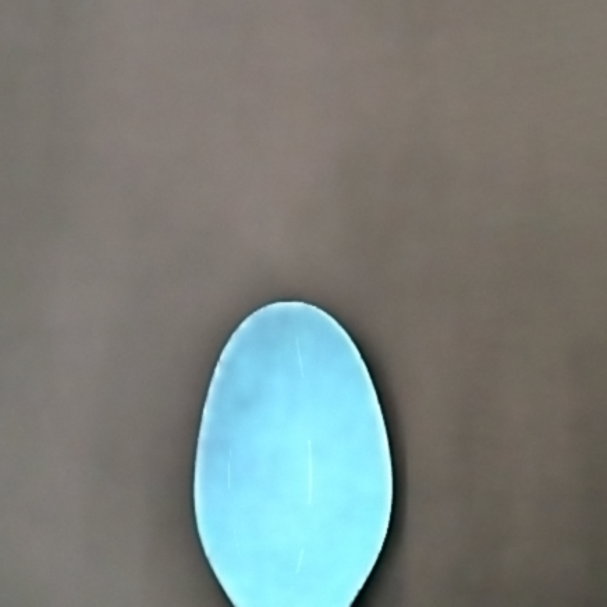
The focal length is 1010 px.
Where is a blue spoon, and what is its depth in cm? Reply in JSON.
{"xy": [273, 506], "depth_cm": 17.6}
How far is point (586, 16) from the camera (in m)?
0.207
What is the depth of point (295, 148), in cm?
19.9
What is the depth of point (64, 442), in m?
0.182
